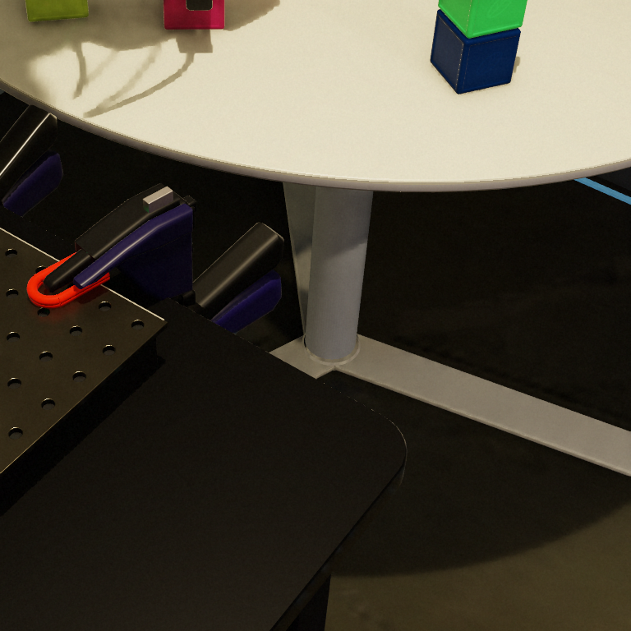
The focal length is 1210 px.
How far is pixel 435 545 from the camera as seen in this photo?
1.55 metres

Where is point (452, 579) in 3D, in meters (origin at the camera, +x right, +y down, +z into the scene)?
(0.171, 0.331, 1.519)

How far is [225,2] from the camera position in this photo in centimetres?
109.7

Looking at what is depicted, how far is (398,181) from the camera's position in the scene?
3.071 feet

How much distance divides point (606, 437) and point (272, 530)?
110.9 cm

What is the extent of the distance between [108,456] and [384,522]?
36.82 inches

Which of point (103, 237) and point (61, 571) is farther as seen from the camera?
point (103, 237)

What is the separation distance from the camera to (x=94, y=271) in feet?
2.32

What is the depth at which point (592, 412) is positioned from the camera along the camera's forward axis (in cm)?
172.4

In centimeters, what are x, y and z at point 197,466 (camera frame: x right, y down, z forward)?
(-6.6, 8.4, 67.9)

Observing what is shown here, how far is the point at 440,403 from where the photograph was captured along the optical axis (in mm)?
1702

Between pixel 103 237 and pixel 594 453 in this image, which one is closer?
pixel 103 237

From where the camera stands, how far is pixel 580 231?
1995 millimetres

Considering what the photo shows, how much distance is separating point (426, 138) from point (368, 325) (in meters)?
0.86

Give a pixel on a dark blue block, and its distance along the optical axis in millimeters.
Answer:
[464, 75], 1004 millimeters

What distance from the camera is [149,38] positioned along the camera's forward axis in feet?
3.45

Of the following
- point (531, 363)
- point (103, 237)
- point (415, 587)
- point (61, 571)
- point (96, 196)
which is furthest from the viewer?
point (96, 196)

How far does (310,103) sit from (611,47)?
0.29 meters
